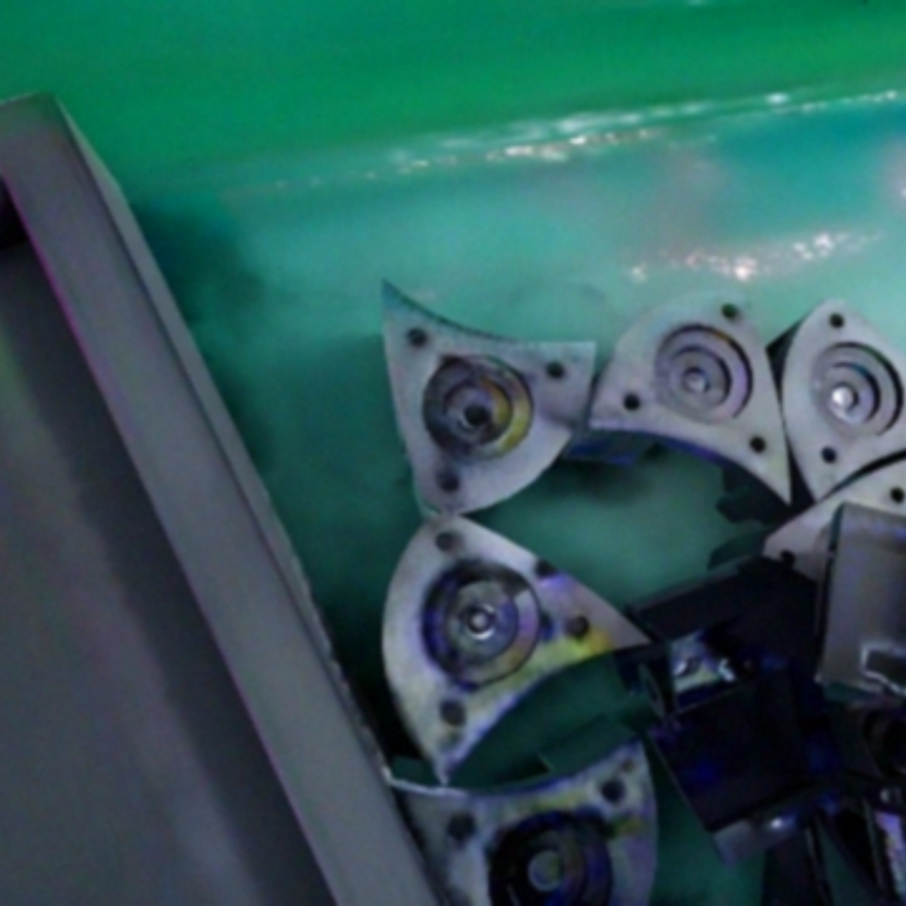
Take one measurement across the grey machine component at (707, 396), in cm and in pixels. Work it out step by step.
Actual size ~ 5.6 cm
Edges: (606, 359), (782, 424)
Size in the image = sqrt((782 - 606)**2 + (424 - 359)**2) = 188 px
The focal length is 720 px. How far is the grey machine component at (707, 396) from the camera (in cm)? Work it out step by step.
Depth = focal length * actual size / size in the image = 720 * 5.6 / 188 = 21.4 cm
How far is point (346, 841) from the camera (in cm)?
16.3
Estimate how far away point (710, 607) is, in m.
0.18
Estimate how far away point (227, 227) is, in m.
0.24
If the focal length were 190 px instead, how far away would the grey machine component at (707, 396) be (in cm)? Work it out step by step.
Depth = focal length * actual size / size in the image = 190 * 5.6 / 188 = 5.7 cm
